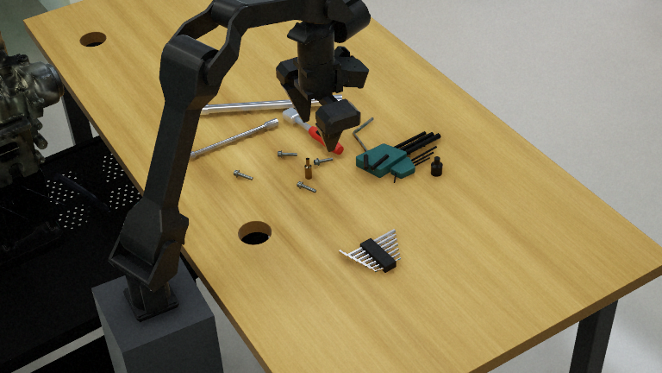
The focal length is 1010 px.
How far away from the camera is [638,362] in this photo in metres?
2.315

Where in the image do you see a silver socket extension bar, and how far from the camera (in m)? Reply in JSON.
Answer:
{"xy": [242, 135], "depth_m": 1.749}

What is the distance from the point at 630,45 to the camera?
3.252 metres

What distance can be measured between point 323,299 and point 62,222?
22.57 inches

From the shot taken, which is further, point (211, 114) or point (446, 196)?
point (211, 114)

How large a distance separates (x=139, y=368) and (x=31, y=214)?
0.420 metres

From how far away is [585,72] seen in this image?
10.341 feet

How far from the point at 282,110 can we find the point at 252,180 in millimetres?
193

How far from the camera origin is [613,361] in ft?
7.607

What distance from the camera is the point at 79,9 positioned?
2.087m

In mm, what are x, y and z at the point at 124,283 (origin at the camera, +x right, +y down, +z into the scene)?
(-308, 145, 1514)

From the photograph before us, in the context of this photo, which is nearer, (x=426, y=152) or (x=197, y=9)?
(x=426, y=152)

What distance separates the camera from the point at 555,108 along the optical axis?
3.021 metres

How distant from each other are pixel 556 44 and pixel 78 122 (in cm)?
171.8

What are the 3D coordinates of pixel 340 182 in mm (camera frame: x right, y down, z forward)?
(16, -6, 1663)

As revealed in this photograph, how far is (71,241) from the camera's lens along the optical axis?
1758mm

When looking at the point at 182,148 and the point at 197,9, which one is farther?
the point at 197,9

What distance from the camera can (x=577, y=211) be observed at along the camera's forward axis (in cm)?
159.4

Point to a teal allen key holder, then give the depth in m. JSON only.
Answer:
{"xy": [396, 156], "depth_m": 1.676}
